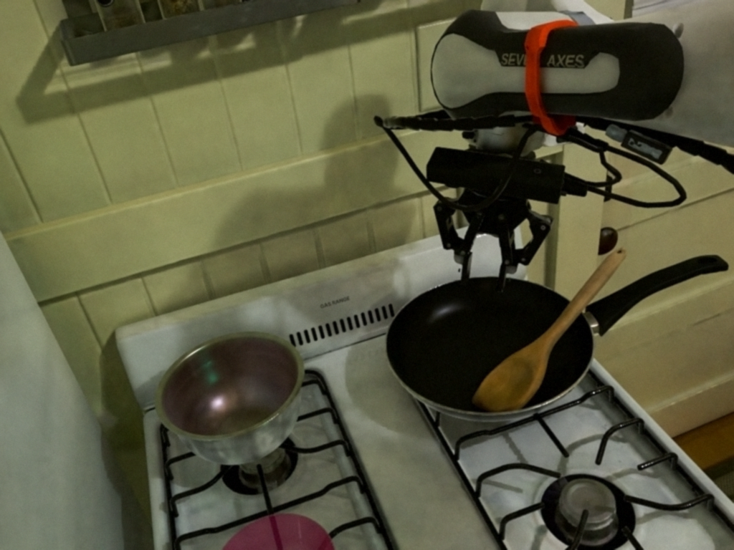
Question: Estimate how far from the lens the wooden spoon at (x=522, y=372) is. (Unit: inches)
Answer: I'd estimate 33.1 inches.

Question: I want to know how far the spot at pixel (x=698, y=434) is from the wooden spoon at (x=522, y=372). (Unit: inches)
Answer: It comes to 52.2 inches.

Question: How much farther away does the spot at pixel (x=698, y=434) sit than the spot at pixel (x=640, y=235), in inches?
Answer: Around 19.0 inches, I think.

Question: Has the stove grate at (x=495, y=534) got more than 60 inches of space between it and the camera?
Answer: no

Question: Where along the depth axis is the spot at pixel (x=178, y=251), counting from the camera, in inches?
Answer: The camera is 35.0 inches from the spot at pixel (x=178, y=251).

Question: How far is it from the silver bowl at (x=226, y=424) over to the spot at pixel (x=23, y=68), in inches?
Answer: That's roughly 18.7 inches.

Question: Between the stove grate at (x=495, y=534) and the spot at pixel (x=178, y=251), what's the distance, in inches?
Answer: The distance is about 20.6 inches.

